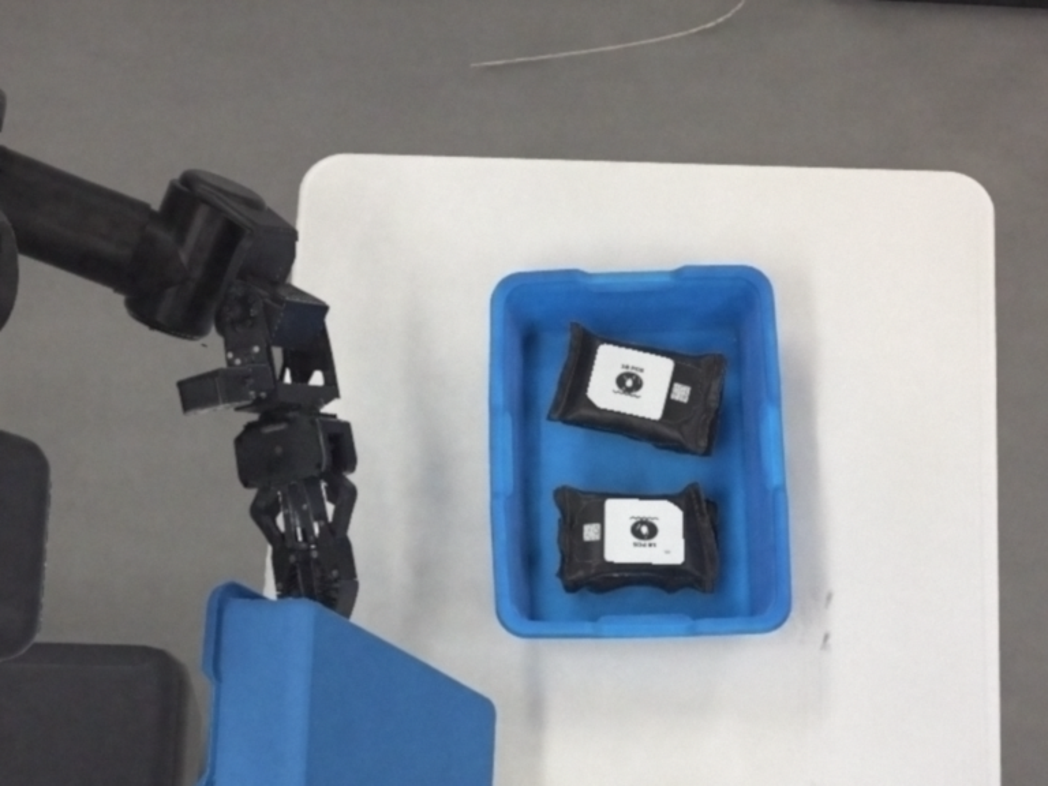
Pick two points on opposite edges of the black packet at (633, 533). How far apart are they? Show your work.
Real size ~ 12.8 cm
Endpoints: (556, 535), (712, 532)
Apparent size = sqrt((712 - 556)**2 + (535 - 532)**2) = 156 px
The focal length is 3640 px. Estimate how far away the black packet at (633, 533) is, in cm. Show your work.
Depth = focal length * real size / apparent size = 3640 * 12.8 / 156 = 298.7 cm
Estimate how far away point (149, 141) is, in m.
4.00
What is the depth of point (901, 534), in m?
3.04
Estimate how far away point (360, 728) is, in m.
2.70
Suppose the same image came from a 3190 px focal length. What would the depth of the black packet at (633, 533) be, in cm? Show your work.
Depth = focal length * real size / apparent size = 3190 * 12.8 / 156 = 261.7 cm
